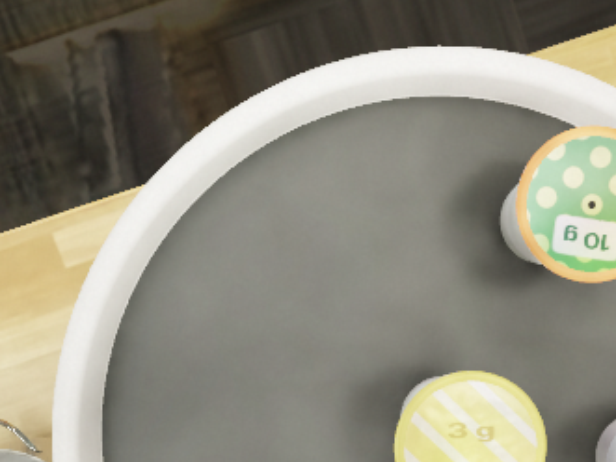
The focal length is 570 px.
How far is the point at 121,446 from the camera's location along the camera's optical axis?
223 mm

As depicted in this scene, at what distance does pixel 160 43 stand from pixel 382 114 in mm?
1075

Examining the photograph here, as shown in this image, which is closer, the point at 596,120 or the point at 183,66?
the point at 596,120

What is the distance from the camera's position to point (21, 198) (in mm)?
1186

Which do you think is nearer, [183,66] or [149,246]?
[149,246]

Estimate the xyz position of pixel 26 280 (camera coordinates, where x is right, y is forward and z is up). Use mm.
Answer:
(-204, 424, -39)

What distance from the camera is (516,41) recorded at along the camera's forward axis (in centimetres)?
119.7

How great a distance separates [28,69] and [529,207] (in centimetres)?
123.6

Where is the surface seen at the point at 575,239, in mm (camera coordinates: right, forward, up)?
(89, 185, -3)

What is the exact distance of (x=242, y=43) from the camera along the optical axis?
1.209 m

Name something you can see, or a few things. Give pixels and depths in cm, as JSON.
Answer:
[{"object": "coffee pod", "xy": [494, 420], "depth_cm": 17.8}]

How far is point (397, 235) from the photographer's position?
0.752 feet

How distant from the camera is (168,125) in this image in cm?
119.5

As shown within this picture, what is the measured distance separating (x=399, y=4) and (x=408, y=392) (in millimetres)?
1119

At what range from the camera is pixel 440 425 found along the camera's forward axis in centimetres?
17.8

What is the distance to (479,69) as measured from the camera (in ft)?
0.728

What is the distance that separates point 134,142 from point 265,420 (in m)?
1.051
